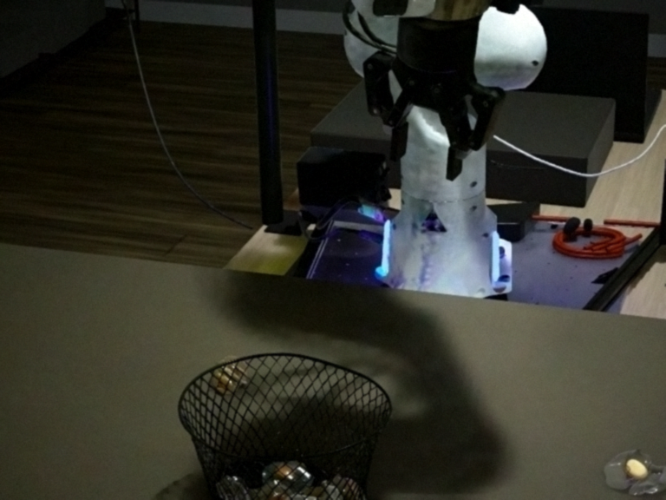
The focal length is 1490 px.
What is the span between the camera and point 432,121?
187.8 cm

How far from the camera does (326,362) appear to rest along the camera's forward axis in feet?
4.756

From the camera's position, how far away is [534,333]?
1.722m

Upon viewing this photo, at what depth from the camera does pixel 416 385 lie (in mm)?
1619

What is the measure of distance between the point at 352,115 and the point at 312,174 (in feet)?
1.286

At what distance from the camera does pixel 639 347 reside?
168.5 centimetres

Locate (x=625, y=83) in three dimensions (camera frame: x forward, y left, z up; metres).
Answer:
(2.569, -0.505, 0.286)

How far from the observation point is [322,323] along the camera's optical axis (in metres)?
1.760

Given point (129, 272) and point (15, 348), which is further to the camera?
point (129, 272)

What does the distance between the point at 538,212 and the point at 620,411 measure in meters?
0.751

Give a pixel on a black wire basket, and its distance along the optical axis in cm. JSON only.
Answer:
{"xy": [313, 471], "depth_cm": 146.2}

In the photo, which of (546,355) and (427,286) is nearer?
(546,355)

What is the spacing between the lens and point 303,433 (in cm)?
153.4

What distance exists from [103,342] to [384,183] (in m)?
0.609

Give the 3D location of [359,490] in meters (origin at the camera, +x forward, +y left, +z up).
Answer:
(1.372, -0.024, -0.221)

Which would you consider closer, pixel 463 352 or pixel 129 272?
pixel 463 352

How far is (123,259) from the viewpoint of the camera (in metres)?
1.940

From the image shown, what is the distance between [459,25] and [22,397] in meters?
0.641

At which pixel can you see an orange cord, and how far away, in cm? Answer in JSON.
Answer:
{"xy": [592, 249], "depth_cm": 215.4}
